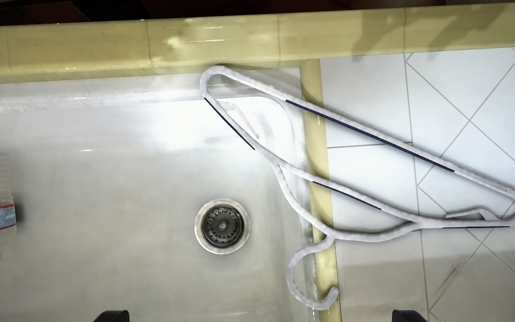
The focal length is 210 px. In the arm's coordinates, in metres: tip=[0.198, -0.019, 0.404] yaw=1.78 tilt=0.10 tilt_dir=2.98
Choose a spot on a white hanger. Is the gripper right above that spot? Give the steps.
White hanger: at (221, 111)
Where the gripper would land: (251, 192)
Offset right in the image ≈ -0.037 m
Offset up in the image ≈ 0.118 m
Image right, in the arm's axes = (cos(yaw), sin(yaw)) = (cos(1.78), sin(1.78)) = (-0.208, 0.978)
Image up, in the arm's axes = (-sin(yaw), cos(yaw)) = (-0.978, -0.208)
Move = offset right · image right + offset up · image up = -0.037 · (-0.208, 0.978) + 0.118 · (-0.978, -0.208) = (-0.108, -0.061) m
Goal = tip + move = (0.198, -0.019) + (-0.108, -0.061) = (0.090, -0.080) m
Length of the move = √((-0.108)² + (-0.061)²) = 0.124 m
Lined up (within 0.02 m)? 0.124 ≥ 0.02, so no
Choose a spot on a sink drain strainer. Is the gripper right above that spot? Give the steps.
Sink drain strainer: at (229, 228)
Where the gripper would land: (251, 192)
Offset right in the image ≈ -0.048 m
Offset up in the image ≈ -0.079 m
Image right, in the arm's axes = (cos(yaw), sin(yaw)) = (cos(1.78), sin(1.78)) = (-0.208, 0.978)
Image up, in the arm's axes = (-sin(yaw), cos(yaw)) = (-0.978, -0.208)
Move = offset right · image right + offset up · image up = -0.048 · (-0.208, 0.978) + (-0.079) · (-0.978, -0.208) = (0.087, -0.031) m
Goal = tip + move = (0.198, -0.019) + (0.087, -0.031) = (0.285, -0.050) m
Length of the move = √(0.087² + (-0.031)²) = 0.092 m
Lined up (within 0.02 m)? 0.092 ≥ 0.02, so no
